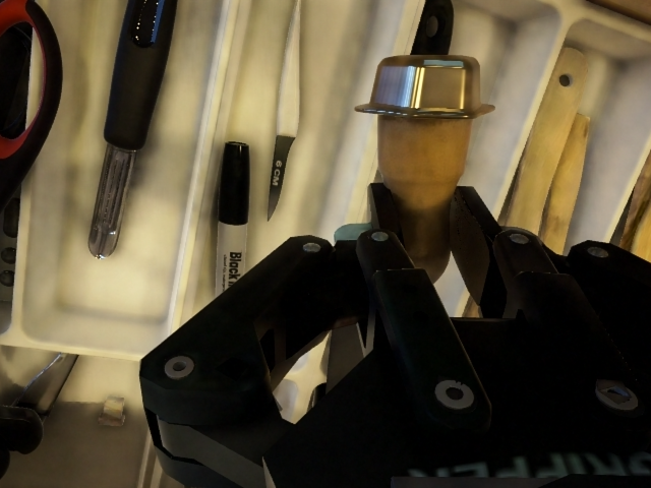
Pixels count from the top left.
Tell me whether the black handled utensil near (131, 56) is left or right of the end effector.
The black handled utensil near (131, 56) is positioned to the gripper's left.

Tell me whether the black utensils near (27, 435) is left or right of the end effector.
The black utensils near (27, 435) is positioned to the gripper's left.

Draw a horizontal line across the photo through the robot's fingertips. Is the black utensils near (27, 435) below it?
Yes.

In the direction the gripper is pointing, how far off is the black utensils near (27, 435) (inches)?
The along-axis distance from the fingertips to the black utensils near (27, 435) works out to 2.0in.

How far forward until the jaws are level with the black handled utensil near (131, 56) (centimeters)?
Along the tool axis, the black handled utensil near (131, 56) sits beyond the tool tip by 13.2cm.

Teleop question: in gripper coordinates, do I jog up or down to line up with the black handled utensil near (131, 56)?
To aim directly at the black handled utensil near (131, 56), the end effector must shift, in its own frame, up.

